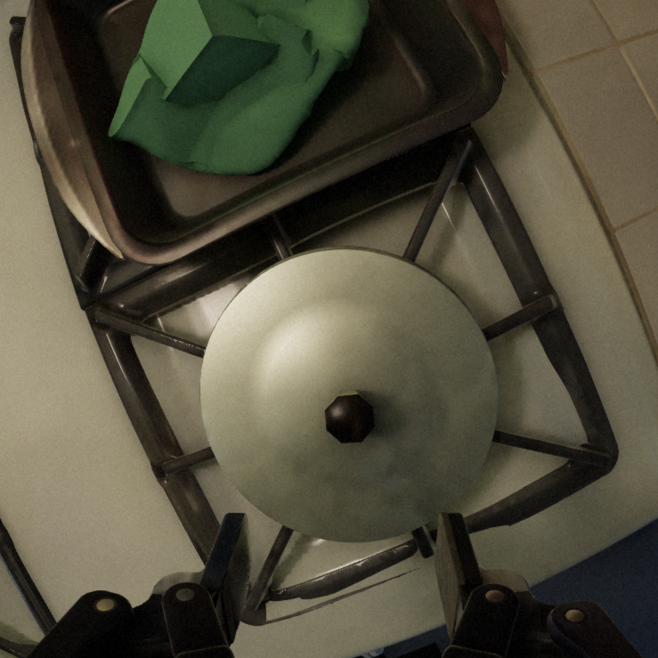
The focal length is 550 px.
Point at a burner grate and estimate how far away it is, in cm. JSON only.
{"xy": [469, 154], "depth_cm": 30.4}
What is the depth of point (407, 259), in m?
0.281
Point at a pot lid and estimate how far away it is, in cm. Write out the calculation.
Position in the image: (346, 384)
Edges: (242, 287), (455, 500)
Apparent size = √((455 − 242)² + (500 − 287)²) = 301 px
Actual size ≈ 15.4 cm
Distance = focal length × actual size ÷ apparent size = 550 × 15.4 ÷ 301 = 28.1 cm
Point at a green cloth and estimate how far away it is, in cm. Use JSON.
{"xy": [237, 62], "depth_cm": 23.2}
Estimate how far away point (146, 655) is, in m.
0.103
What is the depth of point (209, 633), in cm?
9.9
